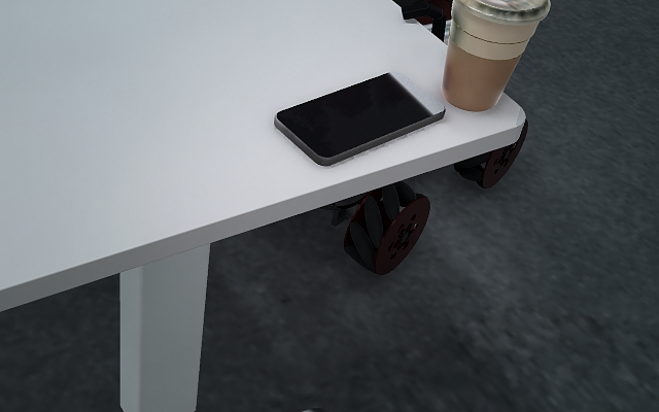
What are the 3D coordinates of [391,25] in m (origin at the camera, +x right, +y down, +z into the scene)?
(0.073, -0.211, 1.089)

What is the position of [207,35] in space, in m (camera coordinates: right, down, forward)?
(-0.132, -0.185, 1.014)

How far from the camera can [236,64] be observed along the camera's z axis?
980mm

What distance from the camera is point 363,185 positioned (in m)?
0.883

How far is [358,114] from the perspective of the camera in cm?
92.5

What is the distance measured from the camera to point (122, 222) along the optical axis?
77.7 centimetres

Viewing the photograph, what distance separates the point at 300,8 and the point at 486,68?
0.263 m

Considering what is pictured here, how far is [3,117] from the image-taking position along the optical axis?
85.7 centimetres

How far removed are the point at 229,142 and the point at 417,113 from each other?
0.196 meters

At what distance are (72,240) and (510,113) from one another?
47.7 centimetres

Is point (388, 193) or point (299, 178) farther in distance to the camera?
point (388, 193)

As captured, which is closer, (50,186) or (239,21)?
(50,186)

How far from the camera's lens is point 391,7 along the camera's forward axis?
3.676 ft

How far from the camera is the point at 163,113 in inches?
35.32

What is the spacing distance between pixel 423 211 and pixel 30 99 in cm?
99.4

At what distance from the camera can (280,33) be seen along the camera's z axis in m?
1.039

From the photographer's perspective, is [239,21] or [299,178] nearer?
[299,178]
